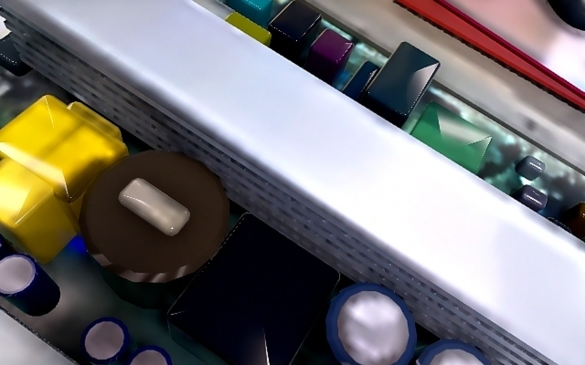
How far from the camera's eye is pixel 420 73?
26.7cm

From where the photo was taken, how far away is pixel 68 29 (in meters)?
0.196

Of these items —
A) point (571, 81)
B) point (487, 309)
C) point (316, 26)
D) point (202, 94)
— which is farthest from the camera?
point (571, 81)

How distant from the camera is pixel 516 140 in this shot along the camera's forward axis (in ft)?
0.996

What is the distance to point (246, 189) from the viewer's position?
0.201 m

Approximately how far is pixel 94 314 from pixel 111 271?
47mm

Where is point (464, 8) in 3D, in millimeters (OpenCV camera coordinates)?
(123, -124, 331)

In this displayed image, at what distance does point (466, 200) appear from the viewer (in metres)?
0.194

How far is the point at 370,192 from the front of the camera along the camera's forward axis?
7.36 inches

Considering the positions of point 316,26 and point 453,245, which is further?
point 316,26

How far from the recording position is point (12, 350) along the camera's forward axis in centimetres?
13.6

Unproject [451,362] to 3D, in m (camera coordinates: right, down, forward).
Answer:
(0.060, 0.068, 0.174)

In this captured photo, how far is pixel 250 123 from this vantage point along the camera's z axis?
19.1 centimetres

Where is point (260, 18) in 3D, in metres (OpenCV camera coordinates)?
(-0.020, -0.106, 0.300)

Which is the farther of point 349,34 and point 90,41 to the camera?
point 349,34

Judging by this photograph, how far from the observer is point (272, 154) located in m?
0.186

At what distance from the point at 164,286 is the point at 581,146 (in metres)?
0.278

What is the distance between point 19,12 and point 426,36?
0.247 meters

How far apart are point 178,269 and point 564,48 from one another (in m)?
0.312

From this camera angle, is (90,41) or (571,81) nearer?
(90,41)

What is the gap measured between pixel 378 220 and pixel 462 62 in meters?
0.188

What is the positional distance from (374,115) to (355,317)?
0.286 feet

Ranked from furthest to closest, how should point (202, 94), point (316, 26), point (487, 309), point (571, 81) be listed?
point (571, 81)
point (316, 26)
point (202, 94)
point (487, 309)
